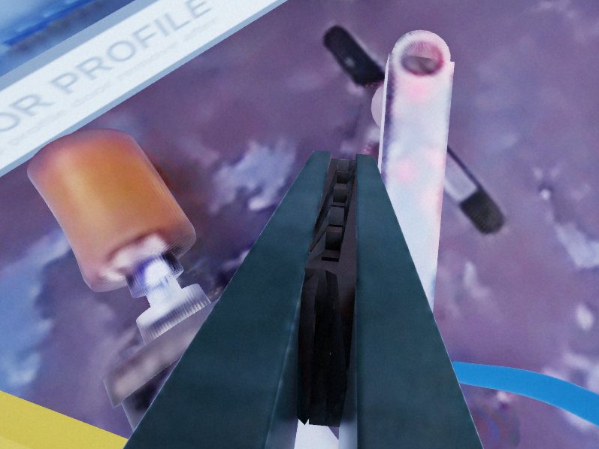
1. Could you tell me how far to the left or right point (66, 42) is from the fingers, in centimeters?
7.7cm left
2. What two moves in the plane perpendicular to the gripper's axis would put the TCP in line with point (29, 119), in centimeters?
9.8cm left and 1.3cm up
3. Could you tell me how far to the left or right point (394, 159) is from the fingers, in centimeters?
1.3cm right
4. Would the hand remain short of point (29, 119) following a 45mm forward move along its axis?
No
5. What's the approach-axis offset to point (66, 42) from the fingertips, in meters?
0.029m
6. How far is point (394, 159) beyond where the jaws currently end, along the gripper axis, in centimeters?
0.5cm
